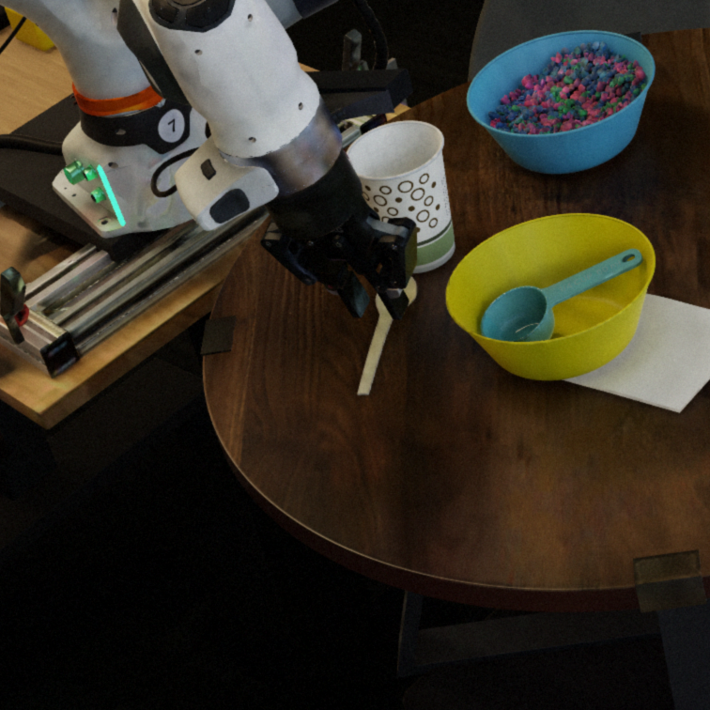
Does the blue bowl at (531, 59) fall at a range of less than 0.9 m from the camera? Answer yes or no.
No
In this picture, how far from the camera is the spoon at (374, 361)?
It's roughly 1.91 m from the lens.
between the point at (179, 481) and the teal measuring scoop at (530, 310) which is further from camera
The point at (179, 481).
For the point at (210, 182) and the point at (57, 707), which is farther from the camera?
I'd go with the point at (57, 707).
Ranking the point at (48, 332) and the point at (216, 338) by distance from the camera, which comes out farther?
The point at (48, 332).
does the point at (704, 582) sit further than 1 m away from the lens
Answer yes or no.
Yes
